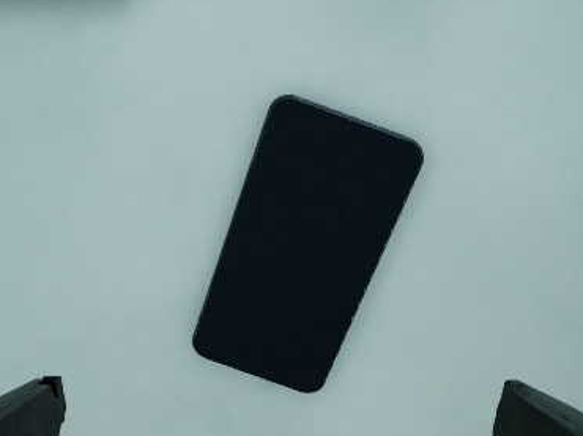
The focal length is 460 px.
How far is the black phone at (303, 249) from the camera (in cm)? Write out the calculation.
Real span ≈ 14.9 cm
Edges: (258, 375), (352, 116)
Span in the image = √((352 - 258)² + (375 - 116)²) = 276 px
Depth = focal length × real span / span in the image = 460 × 14.9 / 276 = 24.8 cm
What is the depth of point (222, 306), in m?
0.249
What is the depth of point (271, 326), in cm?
25.1
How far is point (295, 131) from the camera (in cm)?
22.1
